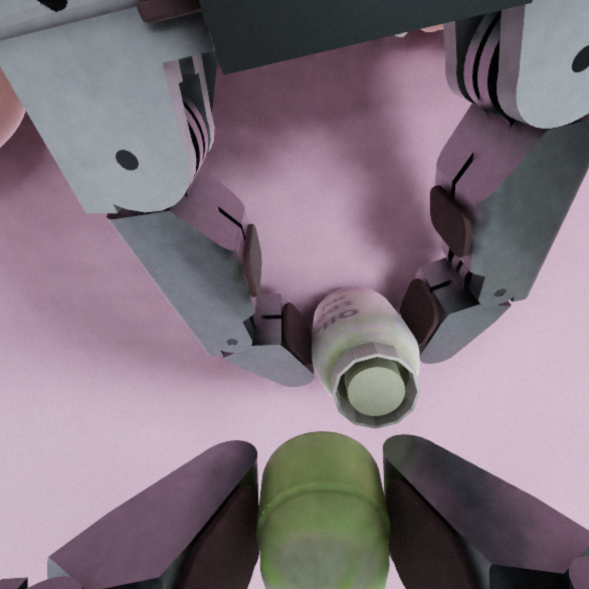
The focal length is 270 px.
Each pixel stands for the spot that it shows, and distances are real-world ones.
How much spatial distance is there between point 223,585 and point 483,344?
190mm

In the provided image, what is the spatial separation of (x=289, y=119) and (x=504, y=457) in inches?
11.81

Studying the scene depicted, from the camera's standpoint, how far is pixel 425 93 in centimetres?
13.1

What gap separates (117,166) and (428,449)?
0.129 meters

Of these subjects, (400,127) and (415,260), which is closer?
(400,127)

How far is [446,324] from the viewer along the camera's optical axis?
12.4 cm

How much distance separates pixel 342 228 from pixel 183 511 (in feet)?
0.471

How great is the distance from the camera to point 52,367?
0.730ft

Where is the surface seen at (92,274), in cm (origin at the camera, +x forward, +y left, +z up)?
(19.1, 13.3, 1.7)

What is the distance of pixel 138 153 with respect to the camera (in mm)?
63

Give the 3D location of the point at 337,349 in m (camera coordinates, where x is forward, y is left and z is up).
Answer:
(0.123, -0.021, -0.023)

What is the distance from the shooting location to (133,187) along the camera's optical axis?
0.228 ft

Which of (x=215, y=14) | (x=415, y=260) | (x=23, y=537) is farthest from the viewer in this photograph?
(x=23, y=537)

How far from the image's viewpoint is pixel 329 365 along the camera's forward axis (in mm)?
126

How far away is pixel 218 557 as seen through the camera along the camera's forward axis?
0.079m

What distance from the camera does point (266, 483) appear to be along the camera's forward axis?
9.4 centimetres

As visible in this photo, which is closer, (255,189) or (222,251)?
(222,251)
